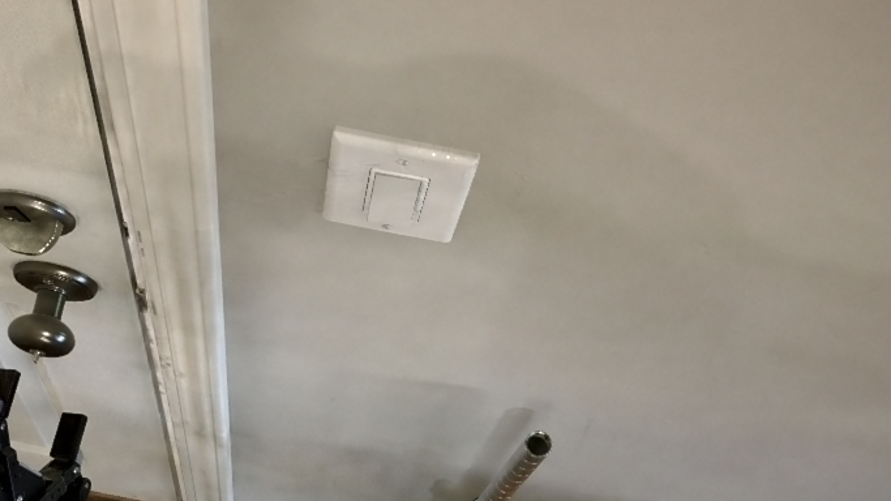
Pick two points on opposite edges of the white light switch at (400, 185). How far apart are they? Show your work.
Real size ≈ 8.0 cm
Edges: (327, 172), (465, 198)
Size in the image = sqrt((465 - 327)^2 + (198 - 172)^2) = 140 px
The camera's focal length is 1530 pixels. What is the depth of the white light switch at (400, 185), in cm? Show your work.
Depth = focal length * real size / size in the image = 1530 * 8.0 / 140 = 87.4 cm
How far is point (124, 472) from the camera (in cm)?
188.6
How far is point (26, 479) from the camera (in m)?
1.14
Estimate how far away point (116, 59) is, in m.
0.78
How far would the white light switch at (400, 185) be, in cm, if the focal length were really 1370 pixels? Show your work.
Depth = focal length * real size / size in the image = 1370 * 8.0 / 140 = 78.3 cm
